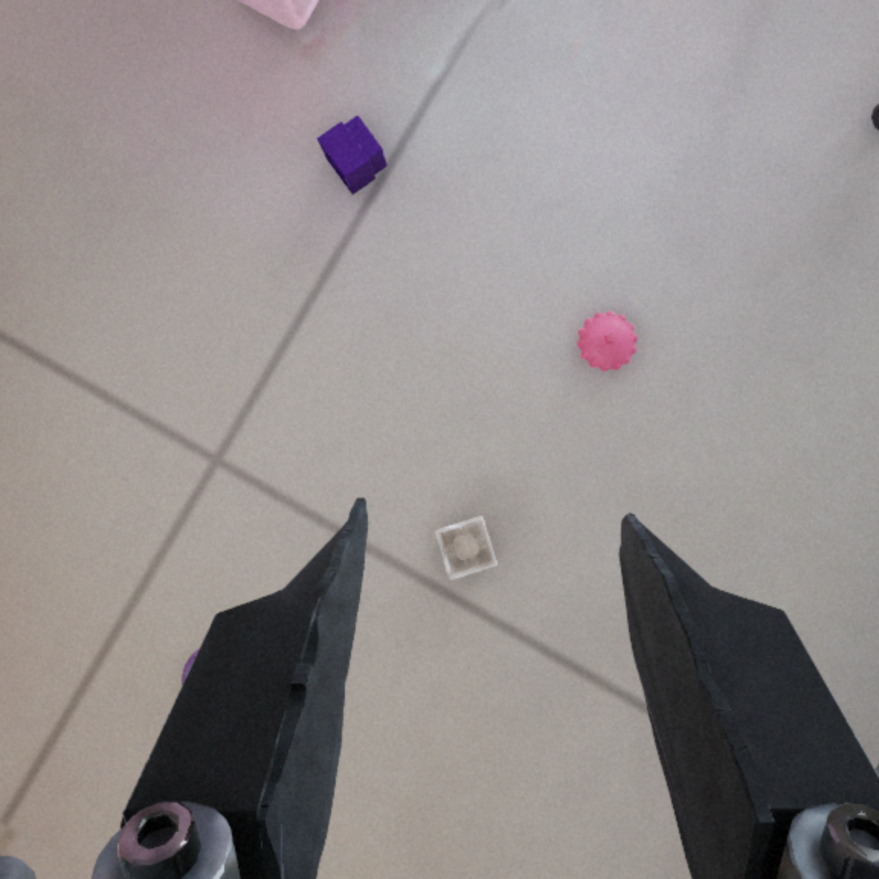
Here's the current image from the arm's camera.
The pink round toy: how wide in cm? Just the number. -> 3
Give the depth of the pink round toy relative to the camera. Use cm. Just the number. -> 33
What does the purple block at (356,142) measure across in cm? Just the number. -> 2
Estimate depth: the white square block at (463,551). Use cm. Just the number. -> 32
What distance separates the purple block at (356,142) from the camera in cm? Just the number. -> 32
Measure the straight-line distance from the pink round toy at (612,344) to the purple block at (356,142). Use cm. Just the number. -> 14
